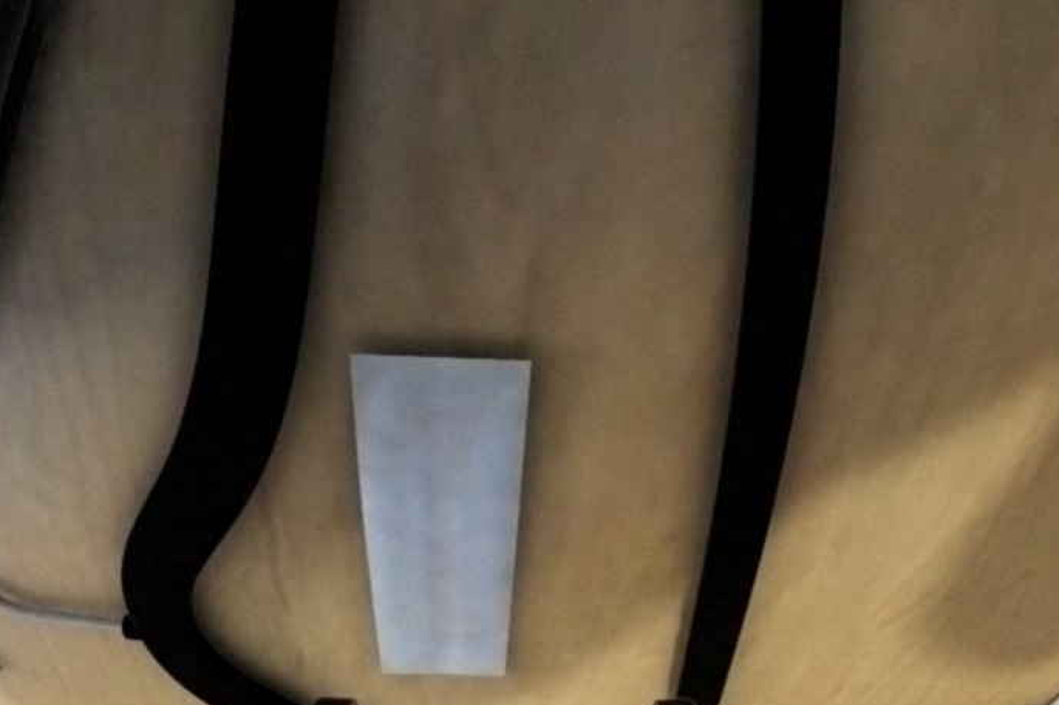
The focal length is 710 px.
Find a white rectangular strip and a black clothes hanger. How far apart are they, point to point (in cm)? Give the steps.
White rectangular strip: at (427, 521), depth ≈ 13.3 cm
Black clothes hanger: at (192, 483), depth ≈ 12.4 cm
Difference across the image ≈ 4.5 cm
Depth difference = 13.3 - 12.4 = 0.9 cm
Distance = sqrt(difference across the image^2 + depth difference^2) = sqrt(4.5^2 + 0.9^2) = 4.6 cm
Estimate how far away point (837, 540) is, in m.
0.145
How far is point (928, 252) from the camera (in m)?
0.111
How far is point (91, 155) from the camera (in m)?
0.100
